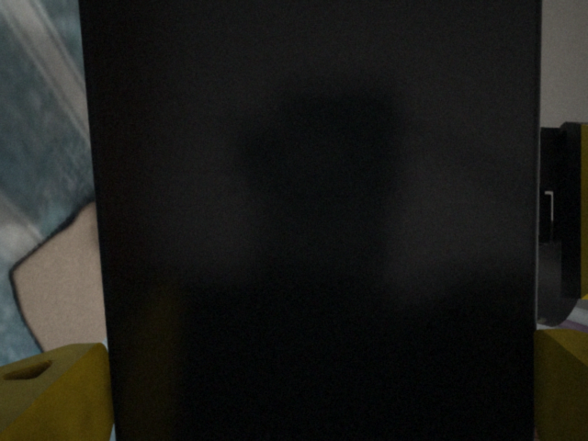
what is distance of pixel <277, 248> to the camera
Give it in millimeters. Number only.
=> 90
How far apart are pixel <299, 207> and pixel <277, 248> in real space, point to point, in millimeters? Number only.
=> 8
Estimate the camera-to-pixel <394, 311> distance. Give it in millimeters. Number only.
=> 90
